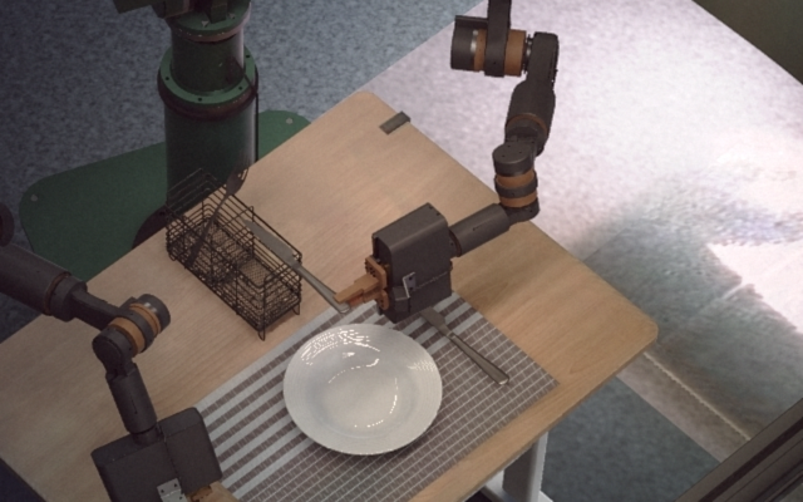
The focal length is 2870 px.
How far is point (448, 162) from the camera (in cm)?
409.9
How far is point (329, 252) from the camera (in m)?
3.992
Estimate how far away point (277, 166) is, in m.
4.083
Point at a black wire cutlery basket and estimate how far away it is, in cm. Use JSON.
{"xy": [201, 266], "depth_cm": 389.1}
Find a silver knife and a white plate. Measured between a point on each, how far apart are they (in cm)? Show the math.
Silver knife: pixel (325, 294), depth ~ 362.9 cm
White plate: pixel (379, 374), depth ~ 385.5 cm
Gap across the image ~ 13.0 cm
Depth gap = 385.5 - 362.9 = 22.6 cm
Distance = sqrt(gap across the image**2 + depth gap**2) = sqrt(13.0**2 + 22.6**2) = 26.1 cm
